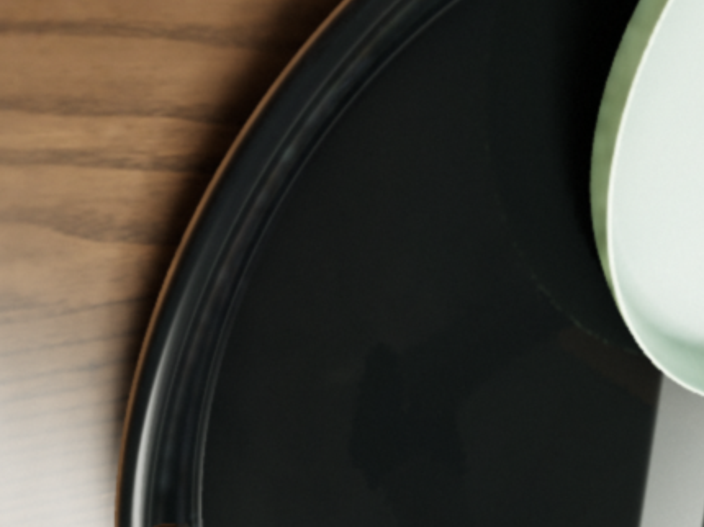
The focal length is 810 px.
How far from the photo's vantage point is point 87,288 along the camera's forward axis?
7.28 inches

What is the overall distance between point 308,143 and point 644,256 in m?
0.11

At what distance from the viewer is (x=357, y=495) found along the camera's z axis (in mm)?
231

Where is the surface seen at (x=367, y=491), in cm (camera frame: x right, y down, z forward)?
(0.4, 6.5, 23.2)

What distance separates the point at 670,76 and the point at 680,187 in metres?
0.04

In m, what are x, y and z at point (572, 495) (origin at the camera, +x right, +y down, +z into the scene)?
(0.071, 0.075, 0.268)

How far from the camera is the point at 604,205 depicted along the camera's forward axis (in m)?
0.20

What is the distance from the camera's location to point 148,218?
7.31 inches

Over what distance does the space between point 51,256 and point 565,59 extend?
140mm

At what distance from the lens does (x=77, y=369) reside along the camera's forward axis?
0.19 meters

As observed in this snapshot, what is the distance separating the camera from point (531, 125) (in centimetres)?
21.8

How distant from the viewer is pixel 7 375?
18.3cm

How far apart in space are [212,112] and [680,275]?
0.505 ft

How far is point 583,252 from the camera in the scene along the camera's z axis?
23.9cm

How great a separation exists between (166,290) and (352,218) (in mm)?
54

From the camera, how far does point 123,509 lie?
18.0 centimetres

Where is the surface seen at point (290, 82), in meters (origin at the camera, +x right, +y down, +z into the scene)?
(-0.013, -0.038, 0.166)
